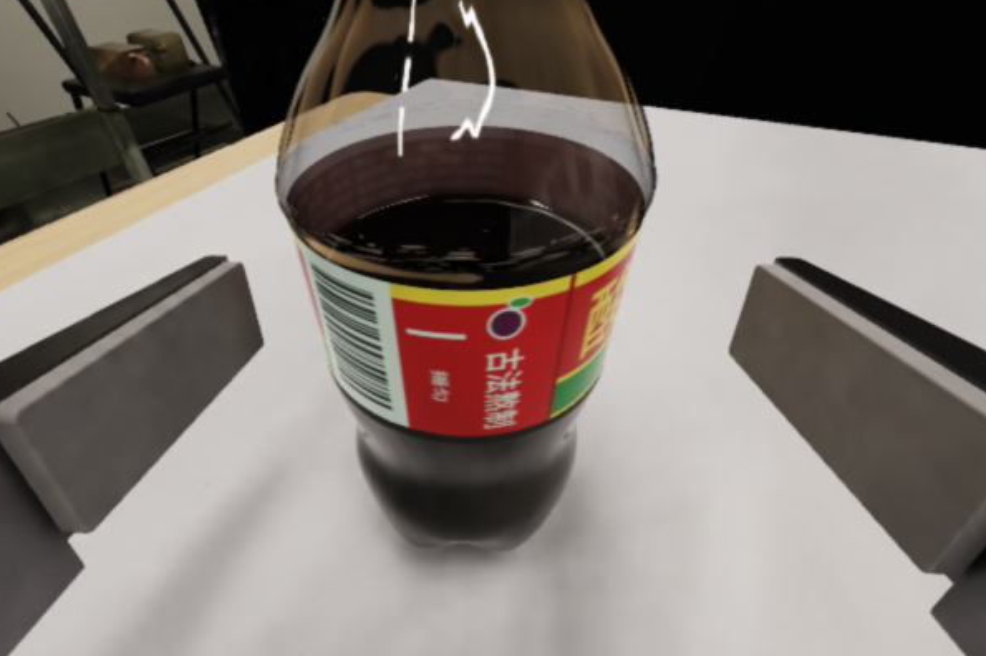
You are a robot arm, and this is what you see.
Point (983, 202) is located 37 centimetres from the end effector's fingertips.
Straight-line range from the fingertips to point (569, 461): 5 centimetres.
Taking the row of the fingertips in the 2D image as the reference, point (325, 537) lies below it.
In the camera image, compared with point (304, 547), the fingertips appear higher.
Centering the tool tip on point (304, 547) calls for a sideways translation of 5 centimetres to the left.
